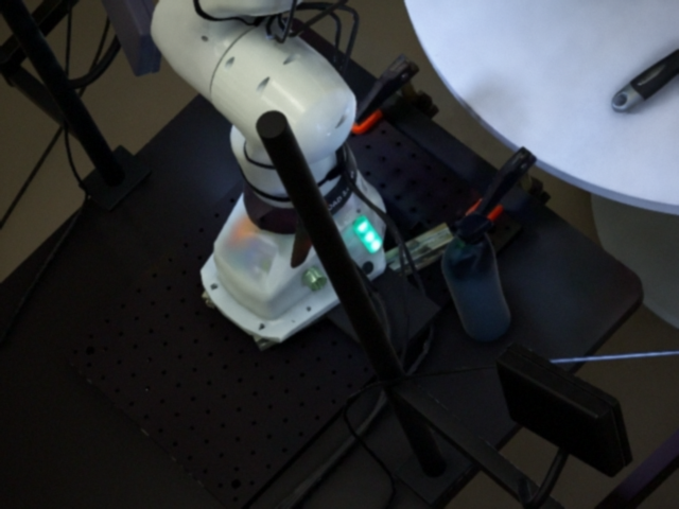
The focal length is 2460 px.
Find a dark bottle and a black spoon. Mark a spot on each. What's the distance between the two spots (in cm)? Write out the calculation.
Dark bottle: pixel (488, 321), depth ~ 267.4 cm
Black spoon: pixel (638, 85), depth ~ 286.6 cm
Gap across the image ~ 32.9 cm
Depth gap = 286.6 - 267.4 = 19.2 cm
Straight-line distance = sqrt(gap across the image**2 + depth gap**2) = sqrt(32.9**2 + 19.2**2) = 38.1 cm
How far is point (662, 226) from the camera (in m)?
3.600
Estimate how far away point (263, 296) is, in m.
2.696
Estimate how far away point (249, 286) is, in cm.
269.9
